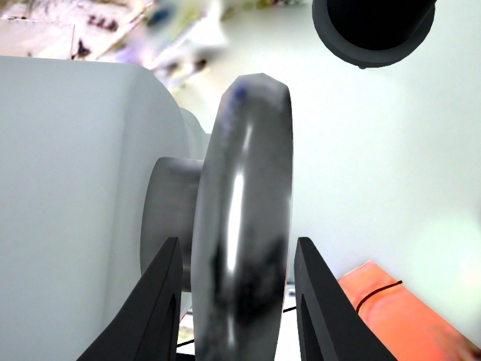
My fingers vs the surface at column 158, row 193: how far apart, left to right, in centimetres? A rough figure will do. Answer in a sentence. I need to move sideways to line up with the surface at column 158, row 193, and the move is 3 centimetres left.
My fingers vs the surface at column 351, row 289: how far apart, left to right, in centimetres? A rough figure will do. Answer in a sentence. I need to move sideways to line up with the surface at column 351, row 289, and the move is 15 centimetres right.
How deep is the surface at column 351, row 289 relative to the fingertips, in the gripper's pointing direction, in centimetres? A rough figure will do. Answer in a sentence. Projected onto the approach axis, the distance from the fingertips to the surface at column 351, row 289 comes to 20 centimetres.
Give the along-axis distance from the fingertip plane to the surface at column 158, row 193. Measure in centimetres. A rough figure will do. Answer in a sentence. Depth-wise, along the approach, the surface at column 158, row 193 lies in front of the fingers by 4 centimetres.
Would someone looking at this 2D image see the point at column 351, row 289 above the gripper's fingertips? No.
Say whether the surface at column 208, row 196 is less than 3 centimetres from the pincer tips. Yes.
